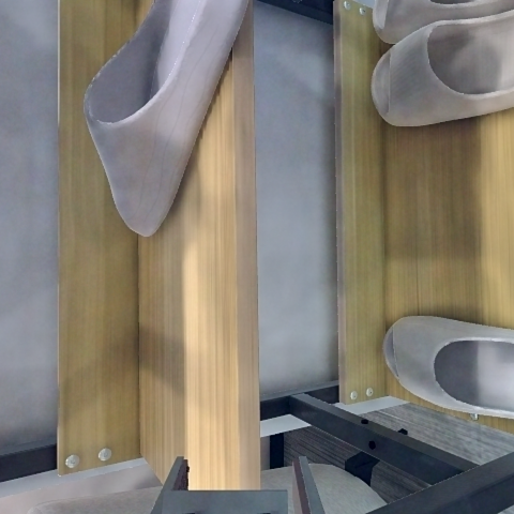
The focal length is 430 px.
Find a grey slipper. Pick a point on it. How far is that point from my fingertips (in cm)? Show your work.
Where the fingertips would meet: at (241, 478), depth ≈ 20.1 cm
Grey slipper: at (436, 367), depth ≈ 54.9 cm
Ahead = object depth - fingertip depth = 54.9 - 20.1 = 34.8 cm
Right of the fingertips ≈ 24.0 cm
Down from the fingertips ≈ 3.8 cm
Straight-line distance = sqrt(ahead^2 + right^2 + down^2) = sqrt(34.8^2 + 24.0^2 + 3.8^2) = 42.4 cm
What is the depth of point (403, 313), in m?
0.613
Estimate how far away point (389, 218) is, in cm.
63.7
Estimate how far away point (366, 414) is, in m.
1.098
